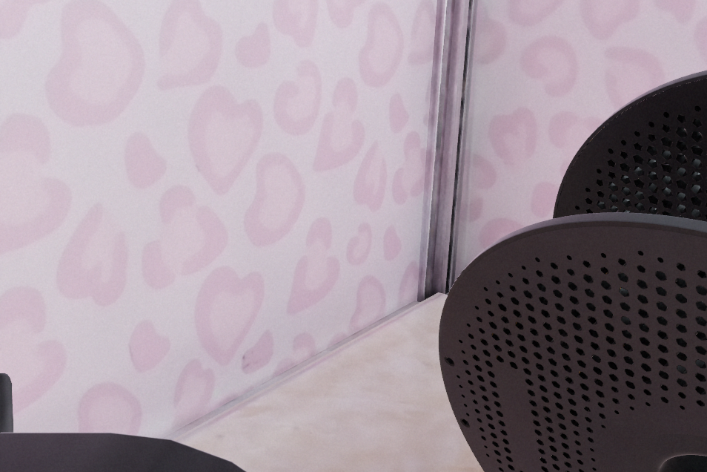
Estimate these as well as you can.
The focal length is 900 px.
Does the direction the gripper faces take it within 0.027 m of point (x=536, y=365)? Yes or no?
no
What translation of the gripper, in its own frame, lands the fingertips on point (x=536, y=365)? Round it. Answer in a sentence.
You'd move 0.02 m to the right, 0.04 m down and 0.14 m forward.
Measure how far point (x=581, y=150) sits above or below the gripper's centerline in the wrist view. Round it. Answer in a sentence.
In the gripper frame, point (x=581, y=150)'s up/down displacement from the approach line is 0.01 m up.
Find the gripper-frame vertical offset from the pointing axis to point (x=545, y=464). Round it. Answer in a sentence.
In the wrist view, the vertical jog that puts the tool tip in line with point (x=545, y=464) is 0.08 m down.
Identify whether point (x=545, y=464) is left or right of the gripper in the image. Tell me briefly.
Point (x=545, y=464) is positioned to the gripper's right.
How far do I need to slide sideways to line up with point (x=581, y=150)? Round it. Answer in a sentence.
Centering the tool tip on point (x=581, y=150) calls for a sideways translation of 0.04 m to the right.
